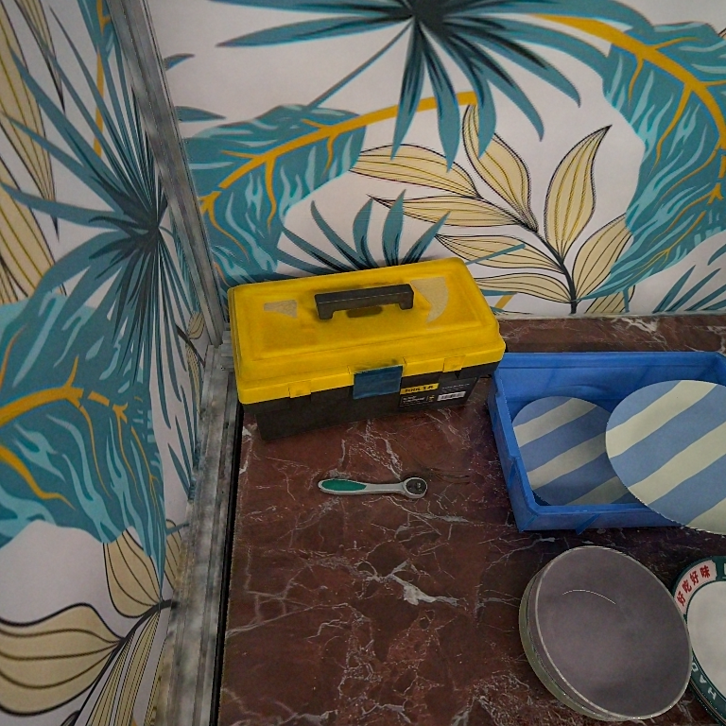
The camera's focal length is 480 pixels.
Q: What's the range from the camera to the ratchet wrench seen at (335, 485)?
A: 65.9 centimetres.
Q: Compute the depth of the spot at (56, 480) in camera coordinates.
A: 34.9 centimetres.
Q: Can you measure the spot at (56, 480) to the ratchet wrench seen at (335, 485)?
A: 37.0 centimetres.
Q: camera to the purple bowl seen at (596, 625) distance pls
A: 54.1 centimetres.
